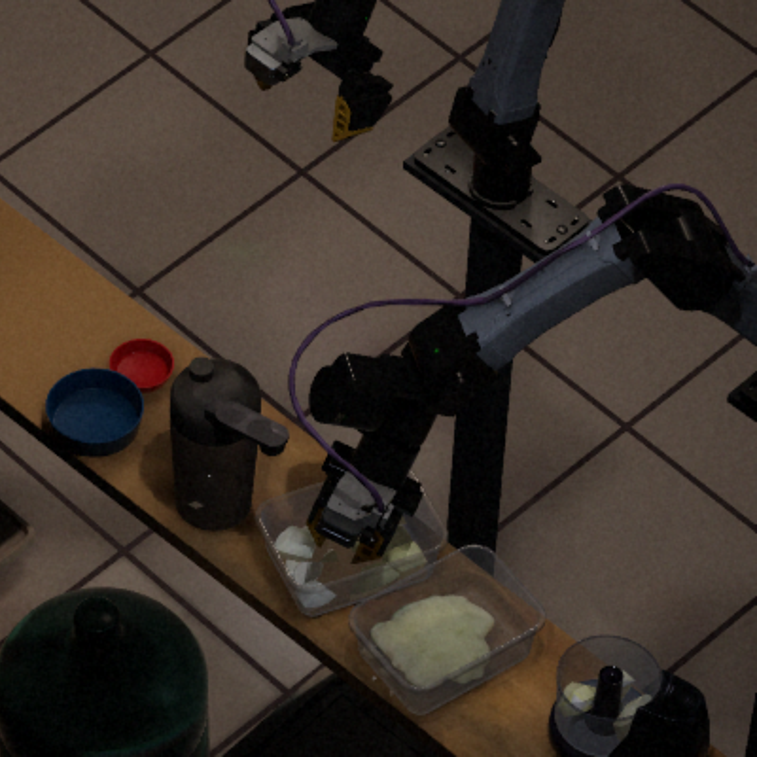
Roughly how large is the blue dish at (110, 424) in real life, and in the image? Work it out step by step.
Physical size ~ 9.8 cm
Edges: (47, 412), (143, 412)
Size in pixels = 143 - 47 = 96 px
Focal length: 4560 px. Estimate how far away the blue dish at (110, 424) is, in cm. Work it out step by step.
Distance = focal length * physical size / size in pixels = 4560 * 9.8 / 96 = 465.5 cm
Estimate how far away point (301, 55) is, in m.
4.427
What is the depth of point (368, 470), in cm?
446.8
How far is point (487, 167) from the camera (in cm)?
481.0
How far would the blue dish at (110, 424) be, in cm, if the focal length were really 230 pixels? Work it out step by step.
Distance = focal length * physical size / size in pixels = 230 * 9.8 / 96 = 23.5 cm
